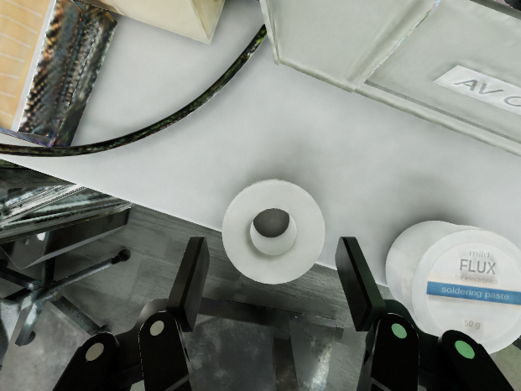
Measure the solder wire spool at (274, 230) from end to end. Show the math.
Physical span ≈ 5.1 cm
Opposite edges: (237, 268), (310, 195)
Span in the image = √((310 - 237)² + (268 - 195)²) = 103 px
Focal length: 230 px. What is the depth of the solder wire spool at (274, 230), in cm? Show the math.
Depth = focal length × physical span / span in the image = 230 × 5.1 / 103 = 11.4 cm
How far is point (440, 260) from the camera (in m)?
0.116
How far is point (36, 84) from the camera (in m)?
0.119
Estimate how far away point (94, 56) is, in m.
0.139
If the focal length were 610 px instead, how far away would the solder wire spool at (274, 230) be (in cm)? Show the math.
Depth = focal length × physical span / span in the image = 610 × 5.1 / 103 = 30.2 cm
